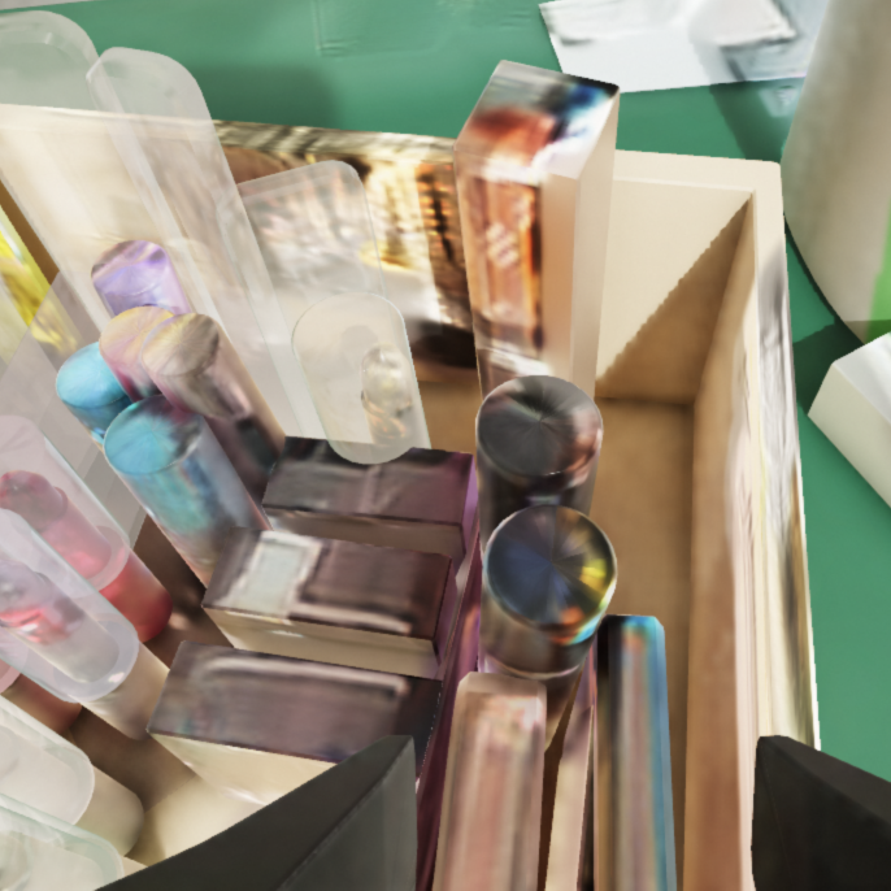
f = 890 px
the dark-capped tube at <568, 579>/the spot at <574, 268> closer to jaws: the dark-capped tube at <568, 579>
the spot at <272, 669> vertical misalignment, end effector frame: 0.025 m down
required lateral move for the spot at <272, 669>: left
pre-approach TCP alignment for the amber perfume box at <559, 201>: 0.001 m to the left, 0.058 m up
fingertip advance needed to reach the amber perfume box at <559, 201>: 0.074 m
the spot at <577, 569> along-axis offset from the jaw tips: 0.038 m
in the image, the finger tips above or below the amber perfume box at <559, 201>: below
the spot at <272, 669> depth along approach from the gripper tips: 0.072 m
